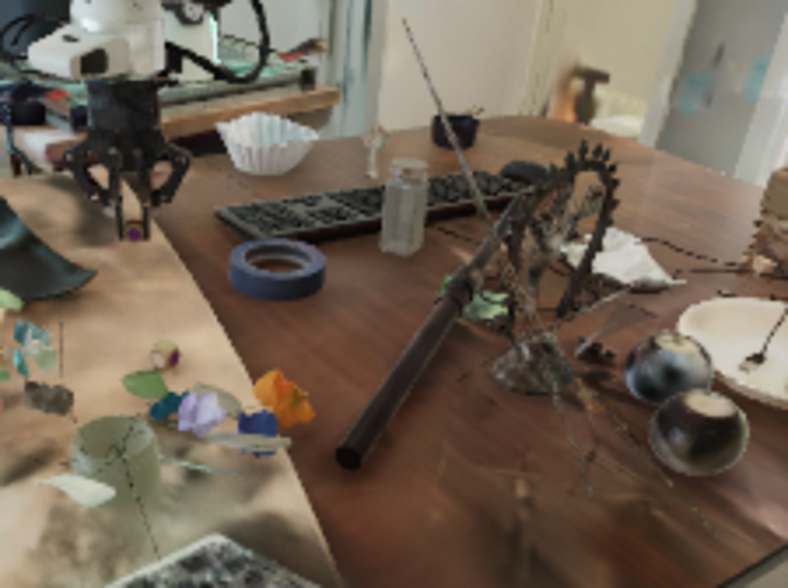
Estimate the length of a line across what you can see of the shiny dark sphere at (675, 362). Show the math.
Real span ≈ 7.6 cm
Edges: (624, 379), (707, 353)
Apparent span = √((707 - 624)² + (379 - 353)²) = 87 px
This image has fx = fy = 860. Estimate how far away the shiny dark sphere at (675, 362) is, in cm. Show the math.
Depth = focal length × real span / apparent span = 860 × 7.6 / 87 = 75.1 cm
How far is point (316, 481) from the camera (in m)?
0.69
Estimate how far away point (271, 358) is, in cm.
83.8
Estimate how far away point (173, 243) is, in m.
1.05
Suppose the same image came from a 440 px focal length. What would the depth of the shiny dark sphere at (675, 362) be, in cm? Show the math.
Depth = focal length × real span / apparent span = 440 × 7.6 / 87 = 38.4 cm
